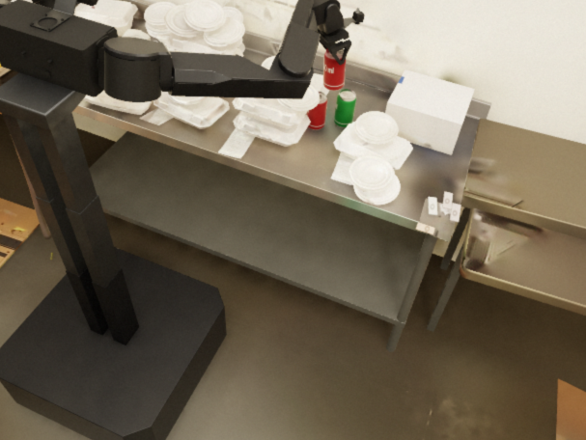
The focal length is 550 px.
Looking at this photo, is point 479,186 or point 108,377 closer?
point 479,186

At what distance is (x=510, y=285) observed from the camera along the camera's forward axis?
1526 millimetres

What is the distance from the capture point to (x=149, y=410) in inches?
70.04

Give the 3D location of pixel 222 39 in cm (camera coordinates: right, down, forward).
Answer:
(-22.8, -58.8, 178.1)

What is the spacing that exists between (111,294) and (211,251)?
0.598m

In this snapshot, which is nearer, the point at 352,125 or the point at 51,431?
the point at 352,125

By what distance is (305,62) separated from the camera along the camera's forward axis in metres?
1.295

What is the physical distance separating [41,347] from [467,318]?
1.668 metres

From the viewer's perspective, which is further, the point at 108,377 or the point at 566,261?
the point at 108,377

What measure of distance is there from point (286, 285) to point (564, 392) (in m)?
1.195

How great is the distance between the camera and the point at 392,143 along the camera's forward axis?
1735 millimetres

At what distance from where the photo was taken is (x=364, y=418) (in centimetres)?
205.4

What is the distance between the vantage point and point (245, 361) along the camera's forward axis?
85.87 inches

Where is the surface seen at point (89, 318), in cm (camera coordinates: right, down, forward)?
(-68.7, 33.3, 188.6)

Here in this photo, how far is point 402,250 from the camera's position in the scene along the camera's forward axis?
2.289 meters

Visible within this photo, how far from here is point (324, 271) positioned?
219.8cm

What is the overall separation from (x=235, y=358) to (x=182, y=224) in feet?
1.942
